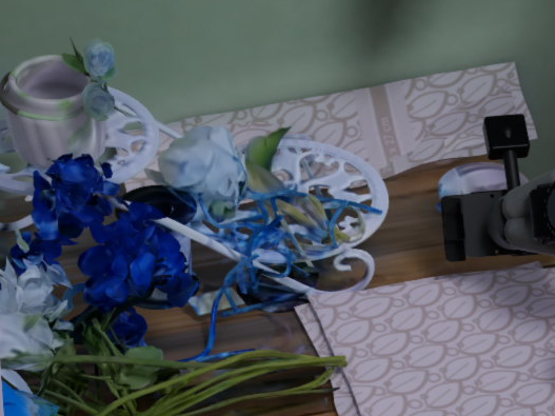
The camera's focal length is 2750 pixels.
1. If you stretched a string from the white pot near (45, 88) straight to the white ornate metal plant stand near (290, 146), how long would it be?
Around 0.32 meters
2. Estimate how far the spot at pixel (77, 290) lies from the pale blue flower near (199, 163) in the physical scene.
Around 0.19 meters
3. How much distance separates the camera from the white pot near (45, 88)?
Around 2.76 meters
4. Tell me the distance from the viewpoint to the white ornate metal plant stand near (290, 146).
Around 2.96 meters
